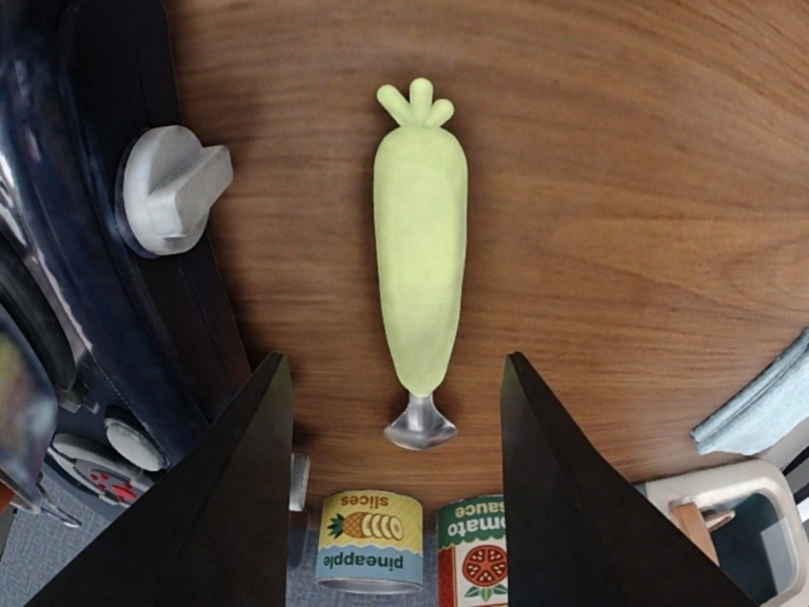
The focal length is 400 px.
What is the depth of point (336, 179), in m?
0.094
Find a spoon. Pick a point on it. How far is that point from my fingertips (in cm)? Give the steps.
Where the fingertips would meet: pixel (396, 378), depth ≈ 7.5 cm
Spoon: pixel (421, 253), depth ≈ 8.9 cm
Forward = object depth − fingertip depth = 8.9 − 7.5 = 1.4 cm
Right of the fingertips ≈ 0.6 cm
Down from the fingertips ≈ -2.6 cm
Distance = √(forward² + right² + down²) = √(1.4² + 0.6² + (-2.6)²) = 3.0 cm
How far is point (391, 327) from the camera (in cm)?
10.5
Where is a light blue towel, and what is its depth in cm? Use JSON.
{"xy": [752, 411], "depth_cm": 15.5}
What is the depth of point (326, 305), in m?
0.121
